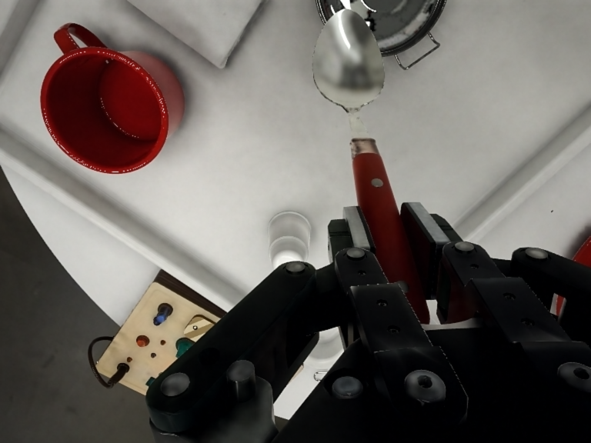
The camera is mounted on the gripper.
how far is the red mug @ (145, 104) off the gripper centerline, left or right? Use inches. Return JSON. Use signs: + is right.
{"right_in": -6.5}

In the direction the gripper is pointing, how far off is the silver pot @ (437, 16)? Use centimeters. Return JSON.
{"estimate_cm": 19.7}

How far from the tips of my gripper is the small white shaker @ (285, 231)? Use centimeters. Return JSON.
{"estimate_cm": 22.2}

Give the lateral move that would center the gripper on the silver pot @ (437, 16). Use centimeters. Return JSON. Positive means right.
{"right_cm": 7.6}

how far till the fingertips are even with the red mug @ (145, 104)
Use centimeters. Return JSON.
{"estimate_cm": 23.9}

